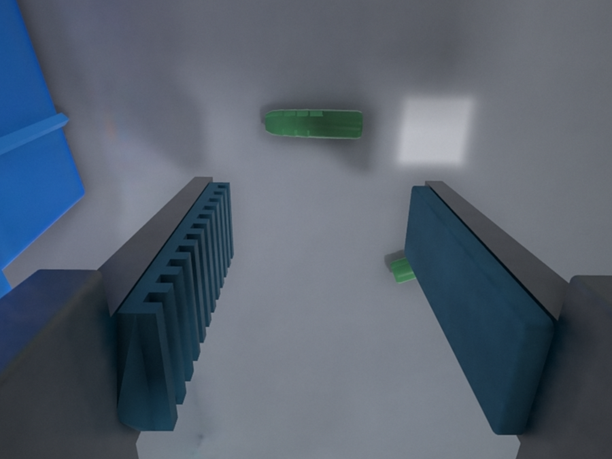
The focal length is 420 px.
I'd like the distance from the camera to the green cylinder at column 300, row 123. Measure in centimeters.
Depth: 10.3 centimeters.

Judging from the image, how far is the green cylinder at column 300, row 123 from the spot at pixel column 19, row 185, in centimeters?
That's roughly 6.4 centimeters.

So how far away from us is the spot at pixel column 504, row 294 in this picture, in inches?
That's 1.8 inches.

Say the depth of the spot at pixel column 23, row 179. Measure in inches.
Somewhere near 3.7 inches.

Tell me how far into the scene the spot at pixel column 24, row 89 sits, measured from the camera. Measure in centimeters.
Depth: 9.7 centimeters.

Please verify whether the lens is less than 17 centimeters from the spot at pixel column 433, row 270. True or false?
True.

